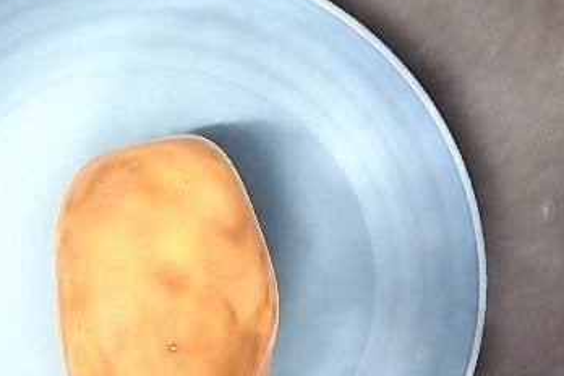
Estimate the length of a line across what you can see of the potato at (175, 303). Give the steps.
Physical size ≈ 5.6 cm
Edge pixels: (56, 327), (275, 283)
Size in pixels = sqrt((275 - 56)^2 + (327 - 283)^2) = 223 px
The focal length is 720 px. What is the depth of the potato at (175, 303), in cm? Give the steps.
Distance = focal length * physical size / size in pixels = 720 * 5.6 / 223 = 18.1 cm
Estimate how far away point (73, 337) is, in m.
0.179
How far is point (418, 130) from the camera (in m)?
0.212
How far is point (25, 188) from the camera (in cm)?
21.7
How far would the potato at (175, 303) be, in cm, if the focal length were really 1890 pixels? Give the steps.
Distance = focal length * physical size / size in pixels = 1890 * 5.6 / 223 = 47.5 cm
